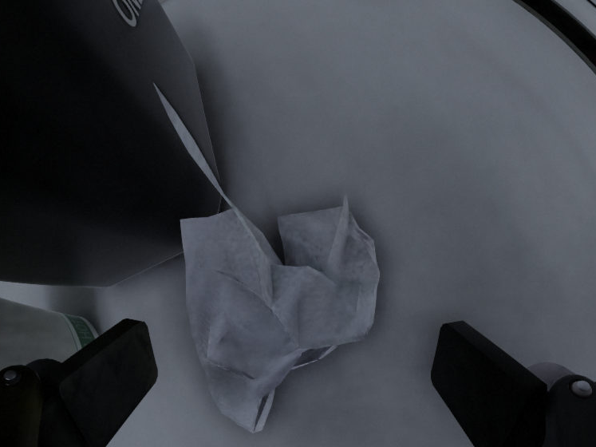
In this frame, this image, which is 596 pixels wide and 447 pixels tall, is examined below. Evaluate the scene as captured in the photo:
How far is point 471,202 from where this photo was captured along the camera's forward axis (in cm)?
10.3

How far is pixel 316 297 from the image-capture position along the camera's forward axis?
7.8 centimetres

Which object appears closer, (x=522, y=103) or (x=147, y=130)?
(x=147, y=130)

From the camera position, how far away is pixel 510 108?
112mm

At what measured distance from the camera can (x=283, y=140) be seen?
130 mm

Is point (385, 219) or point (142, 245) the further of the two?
point (385, 219)

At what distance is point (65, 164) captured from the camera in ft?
0.13

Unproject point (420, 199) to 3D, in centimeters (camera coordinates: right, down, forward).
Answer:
(5.5, -1.1, 10.9)

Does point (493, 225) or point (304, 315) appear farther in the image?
point (493, 225)

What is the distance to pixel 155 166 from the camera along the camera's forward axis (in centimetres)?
6.9

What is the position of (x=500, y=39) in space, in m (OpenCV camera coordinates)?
(0.168, -0.153, 0.128)

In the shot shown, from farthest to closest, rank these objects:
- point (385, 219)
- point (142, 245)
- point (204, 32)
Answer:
point (204, 32) → point (385, 219) → point (142, 245)

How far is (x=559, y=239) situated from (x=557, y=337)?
0.05 meters

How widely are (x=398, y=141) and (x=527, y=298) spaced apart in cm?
10.2

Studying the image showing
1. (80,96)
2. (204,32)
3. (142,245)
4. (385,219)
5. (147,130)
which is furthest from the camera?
(204,32)

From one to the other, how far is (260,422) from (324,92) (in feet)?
0.55

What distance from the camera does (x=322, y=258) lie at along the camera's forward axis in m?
0.09

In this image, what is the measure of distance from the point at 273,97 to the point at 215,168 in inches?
2.28

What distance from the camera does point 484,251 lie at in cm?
9.6

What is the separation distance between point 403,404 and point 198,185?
0.409ft

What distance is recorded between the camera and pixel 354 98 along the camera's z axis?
0.13 metres

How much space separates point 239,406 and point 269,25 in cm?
24.6

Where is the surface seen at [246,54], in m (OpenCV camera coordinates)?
(-0.038, -0.123, 0.159)
